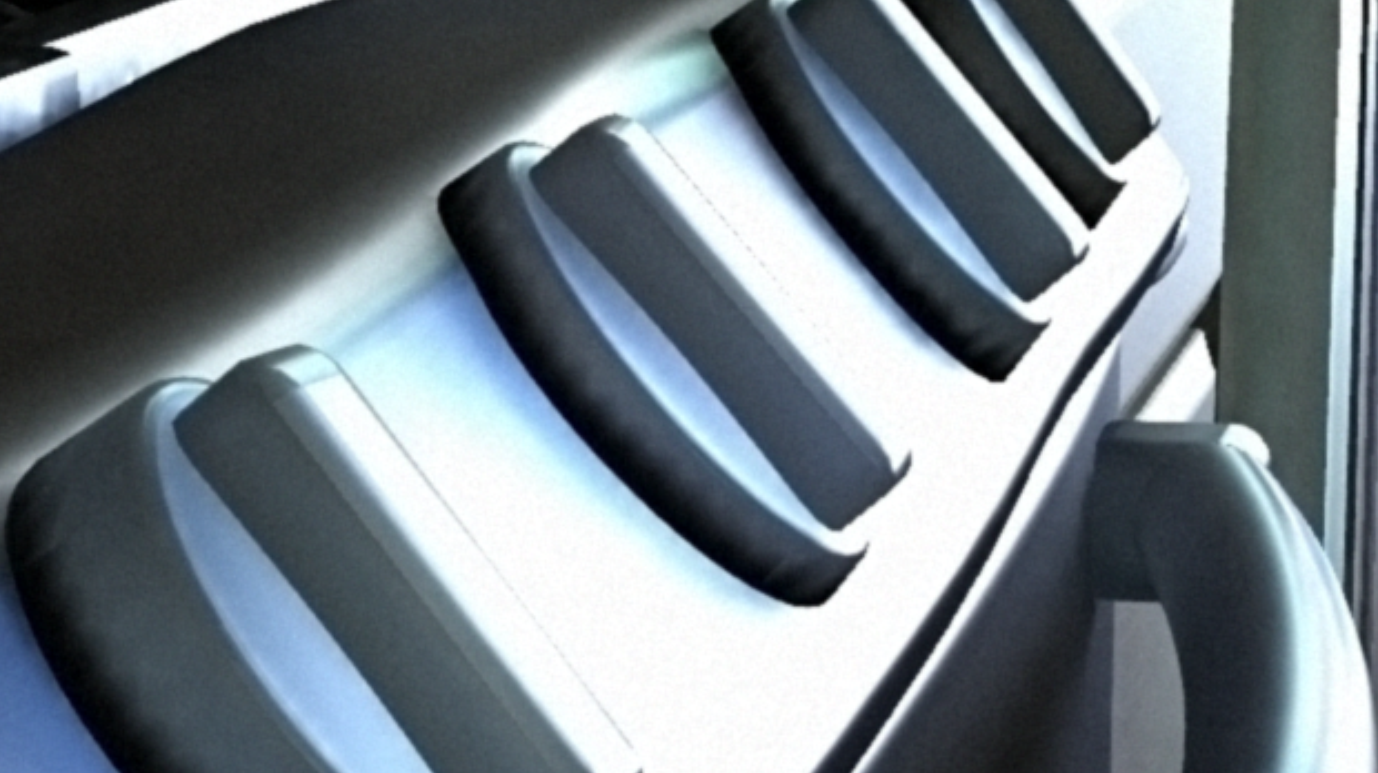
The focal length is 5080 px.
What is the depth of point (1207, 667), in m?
0.697
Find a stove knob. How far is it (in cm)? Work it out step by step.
Pixel: (765, 405)
Edge pixels: (499, 148), (855, 566)
Apparent size = √((855 − 499)² + (566 − 148)²) = 549 px
Physical size ≈ 5.7 cm
Distance = focal length × physical size / apparent size = 5080 × 5.7 / 549 = 52.7 cm
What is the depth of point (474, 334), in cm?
50.4
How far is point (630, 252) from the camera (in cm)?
52.1
